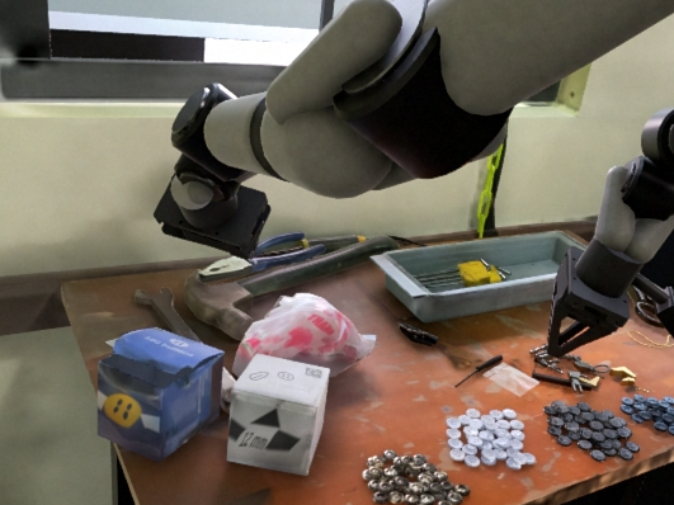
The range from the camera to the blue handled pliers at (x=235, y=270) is 89.3 cm.
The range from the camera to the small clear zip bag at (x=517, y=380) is 79.9 cm.
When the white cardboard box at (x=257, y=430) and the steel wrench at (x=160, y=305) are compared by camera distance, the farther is the steel wrench.
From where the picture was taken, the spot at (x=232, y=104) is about 56.5 cm away.
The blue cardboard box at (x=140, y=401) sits 63.3 cm from the camera.
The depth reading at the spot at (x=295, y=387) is 63.7 cm.
